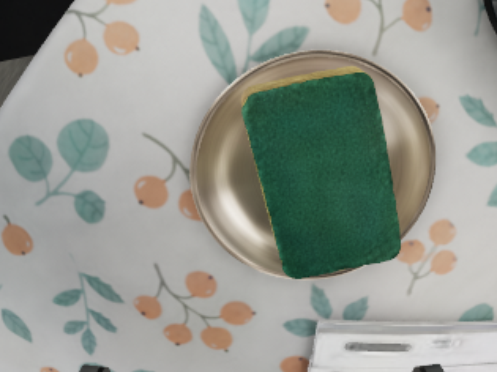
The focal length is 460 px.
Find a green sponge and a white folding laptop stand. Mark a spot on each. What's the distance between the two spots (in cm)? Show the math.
Green sponge: pixel (319, 232), depth ≈ 23.8 cm
White folding laptop stand: pixel (493, 355), depth ≈ 28.2 cm
Difference across the image ≈ 17.7 cm
Depth difference = 28.2 - 23.8 = 4.4 cm
Total distance = sqrt(difference across the image^2 + depth difference^2) = sqrt(17.7^2 + 4.4^2) = 18.2 cm
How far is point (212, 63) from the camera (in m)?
0.25
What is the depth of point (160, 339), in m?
0.30
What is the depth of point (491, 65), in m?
0.24
